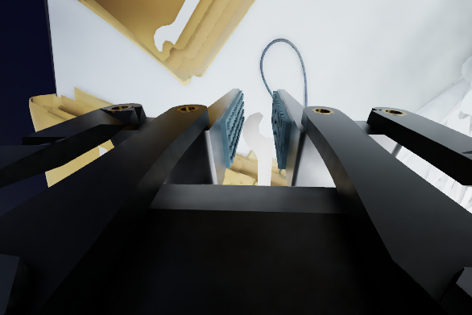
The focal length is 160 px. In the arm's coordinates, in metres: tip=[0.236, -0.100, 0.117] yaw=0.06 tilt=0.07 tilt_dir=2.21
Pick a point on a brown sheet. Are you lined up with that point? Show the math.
Brown sheet: at (149, 8)
Spot straight below the gripper: (263, 88)
Error right in the picture ≈ -0.130 m
Error up in the picture ≈ 0.083 m
Picture right, in the arm's axes = (cos(yaw), sin(yaw)) = (cos(0.06), sin(0.06)) = (0.998, 0.060)
Picture up, in the arm's axes = (-sin(yaw), cos(yaw)) = (-0.060, 0.998)
Move = error right × picture right + error up × picture up = -0.130 × (0.998, 0.060) + 0.083 × (-0.060, 0.998) = (-0.135, 0.075) m
Target = tip + move = (0.236, -0.100) + (-0.135, 0.075) = (0.101, -0.025) m
Length of the move = √((-0.135)² + 0.075²) = 0.154 m
Lined up (within 0.02 m)? 0.154 ≥ 0.02, so no
